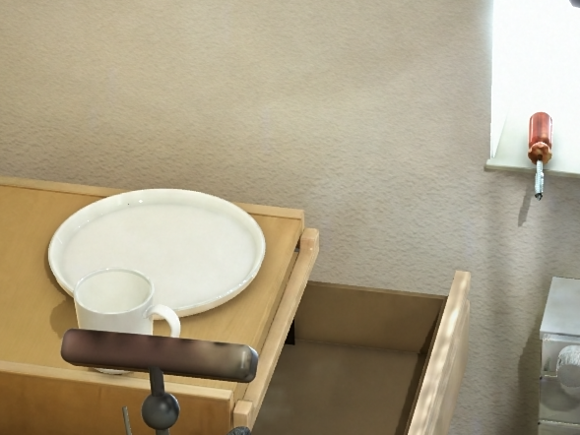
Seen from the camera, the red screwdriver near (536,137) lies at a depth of 3.2m.
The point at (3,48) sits 3.3m from the camera.
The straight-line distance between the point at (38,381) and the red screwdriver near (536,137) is 0.7m.
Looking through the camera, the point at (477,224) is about 3.3m away.
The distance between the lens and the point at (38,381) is 3.0m.
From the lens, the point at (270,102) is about 3.3m away.
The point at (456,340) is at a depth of 3.2m.
